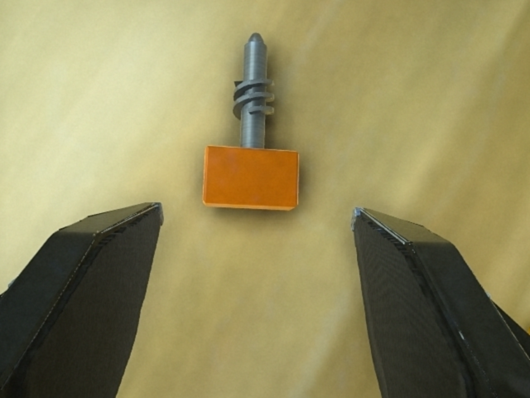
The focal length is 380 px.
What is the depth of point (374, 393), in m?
0.105
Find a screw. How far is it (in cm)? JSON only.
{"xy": [233, 172], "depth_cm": 10.2}
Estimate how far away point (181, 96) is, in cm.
11.8
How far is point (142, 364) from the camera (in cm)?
10.6
